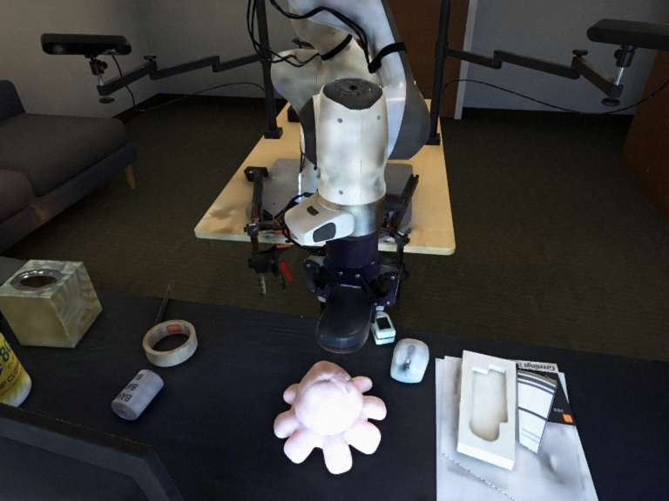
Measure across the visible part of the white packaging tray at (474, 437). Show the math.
Physical size ≈ 8.5 cm
Edge pixels: (459, 408), (514, 411)
Size in pixels = √((514 - 459)² + (411 - 408)²) = 55 px
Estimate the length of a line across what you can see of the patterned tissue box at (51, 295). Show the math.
Physical size ≈ 16.5 cm
Edge pixels: (49, 345), (53, 261)
Size in pixels = √((53 - 49)² + (345 - 261)²) = 84 px
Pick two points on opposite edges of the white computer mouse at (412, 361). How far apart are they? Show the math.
Physical size ≈ 6.2 cm
Edge pixels: (392, 357), (427, 364)
Size in pixels = √((427 - 392)² + (364 - 357)²) = 36 px
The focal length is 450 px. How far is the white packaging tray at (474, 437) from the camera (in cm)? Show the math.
Distance = focal length · physical size / size in pixels = 450 · 8.5 / 55 = 69.5 cm
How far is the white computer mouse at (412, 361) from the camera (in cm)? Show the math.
Distance = focal length · physical size / size in pixels = 450 · 6.2 / 36 = 77.5 cm
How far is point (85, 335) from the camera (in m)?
0.898
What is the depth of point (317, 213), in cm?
56.1
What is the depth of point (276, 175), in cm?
143.2
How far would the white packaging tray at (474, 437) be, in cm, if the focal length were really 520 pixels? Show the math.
Distance = focal length · physical size / size in pixels = 520 · 8.5 / 55 = 80.4 cm
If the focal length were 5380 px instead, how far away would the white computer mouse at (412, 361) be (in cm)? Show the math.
Distance = focal length · physical size / size in pixels = 5380 · 6.2 / 36 = 926.6 cm
